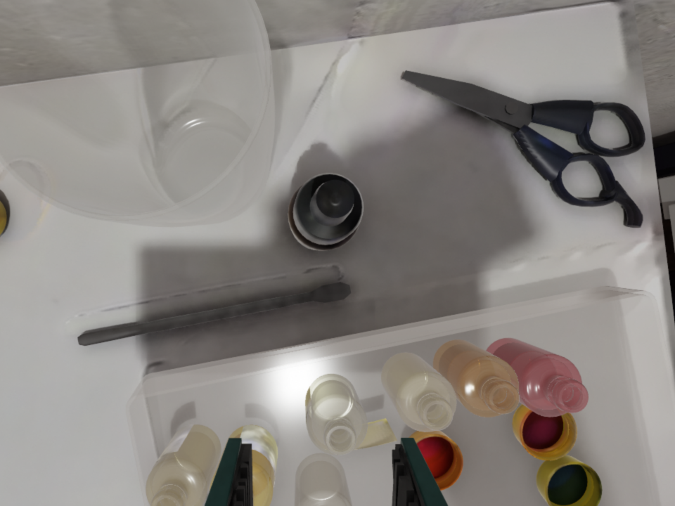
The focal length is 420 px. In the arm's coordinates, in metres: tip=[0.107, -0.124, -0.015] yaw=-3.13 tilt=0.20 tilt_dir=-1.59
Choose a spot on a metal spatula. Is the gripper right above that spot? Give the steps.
Metal spatula: pixel (278, 303)
Spot straight below the gripper: (315, 423)
Gap right in the image ≈ -0.016 m
Gap up in the image ≈ 0.045 m
Image right, in the arm's axes = (cos(yaw), sin(yaw)) = (cos(-3.13), sin(-3.13)) = (-1.000, -0.012)
Image up, in the arm's axes = (-sin(yaw), cos(yaw)) = (0.012, -1.000)
Move = gap right · image right + gap up · image up = -0.016 · (-1.000, -0.012) + 0.045 · (0.012, -1.000) = (0.017, -0.045) m
Target = tip + move = (0.107, -0.124) + (0.017, -0.045) = (0.124, -0.169) m
Length of the move = √(0.017² + (-0.045)²) = 0.048 m
Lined up (within 0.02 m)? 0.048 ≥ 0.02, so no
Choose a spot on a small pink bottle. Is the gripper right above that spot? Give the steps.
Small pink bottle: pixel (552, 384)
Spot straight below the gripper: (315, 423)
Gap right in the image ≈ 0.090 m
Gap up in the image ≈ 0.019 m
Image right, in the arm's axes = (cos(yaw), sin(yaw)) = (cos(-3.13), sin(-3.13)) = (-1.000, -0.012)
Image up, in the arm's axes = (-sin(yaw), cos(yaw)) = (0.012, -1.000)
Move = gap right · image right + gap up · image up = 0.090 · (-1.000, -0.012) + 0.019 · (0.012, -1.000) = (-0.090, -0.020) m
Target = tip + move = (0.107, -0.124) + (-0.090, -0.020) = (0.017, -0.144) m
Length of the move = √((-0.090)² + (-0.020)²) = 0.092 m
Lined up (within 0.02 m)? 0.092 ≥ 0.02, so no
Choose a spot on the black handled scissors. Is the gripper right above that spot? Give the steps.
Black handled scissors: pixel (553, 157)
Spot straight below the gripper: (315, 423)
Gap right in the image ≈ 0.114 m
Gap up in the image ≈ 0.115 m
Image right, in the arm's axes = (cos(yaw), sin(yaw)) = (cos(-3.13), sin(-3.13)) = (-1.000, -0.012)
Image up, in the arm's axes = (-sin(yaw), cos(yaw)) = (0.012, -1.000)
Move = gap right · image right + gap up · image up = 0.114 · (-1.000, -0.012) + 0.115 · (0.012, -1.000) = (-0.113, -0.116) m
Target = tip + move = (0.107, -0.124) + (-0.113, -0.116) = (-0.006, -0.240) m
Length of the move = √((-0.113)² + (-0.116)²) = 0.162 m
Lined up (within 0.02 m)? 0.162 ≥ 0.02, so no
